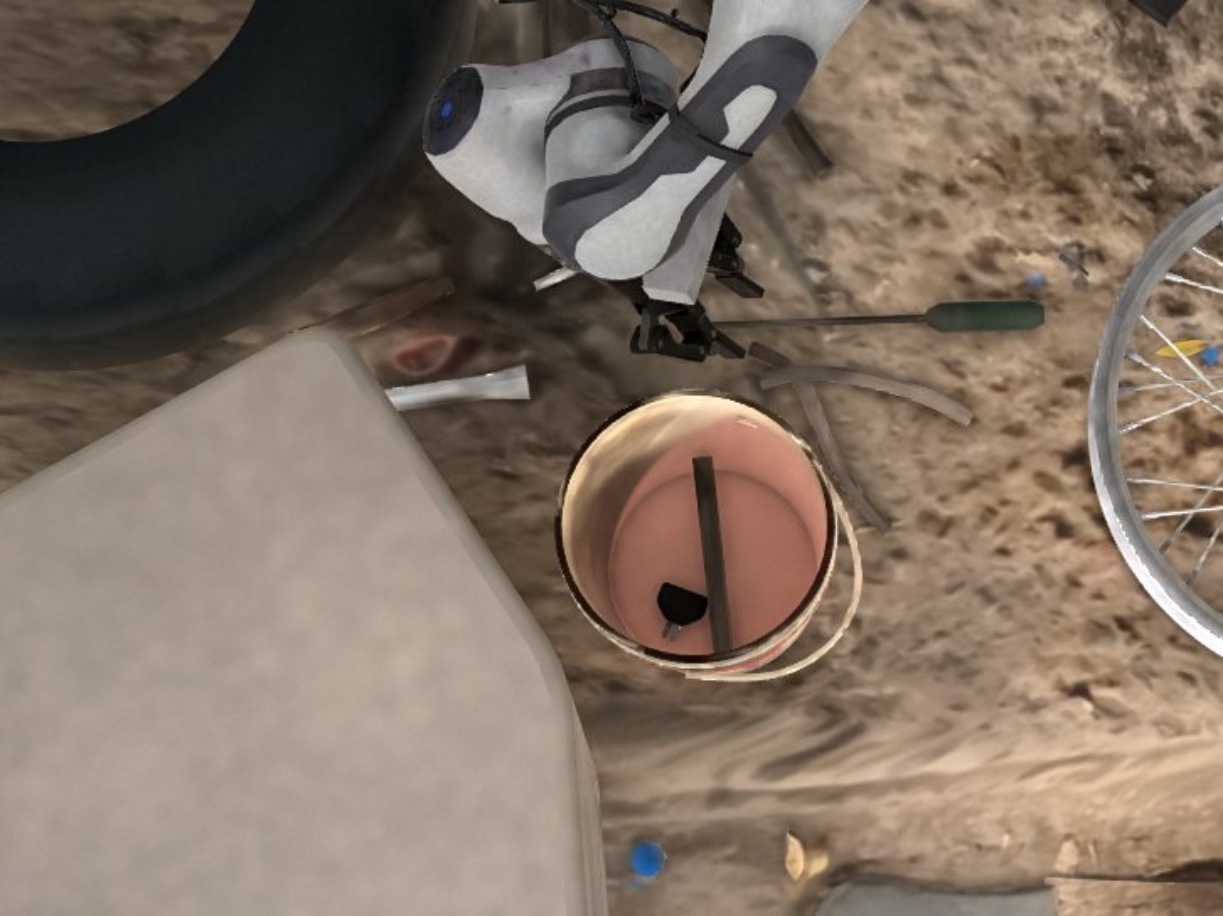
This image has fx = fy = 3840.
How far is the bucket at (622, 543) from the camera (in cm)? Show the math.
Real span ≈ 20.8 cm
Edge pixels: (582, 611), (825, 474)
Span in the image = sqrt((825 - 582)^2 + (611 - 474)^2) = 279 px
Distance from the camera = focal length * real span / span in the image = 3840 * 20.8 / 279 = 286.3 cm
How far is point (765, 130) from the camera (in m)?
2.60
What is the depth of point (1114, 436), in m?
3.03
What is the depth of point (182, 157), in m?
2.90
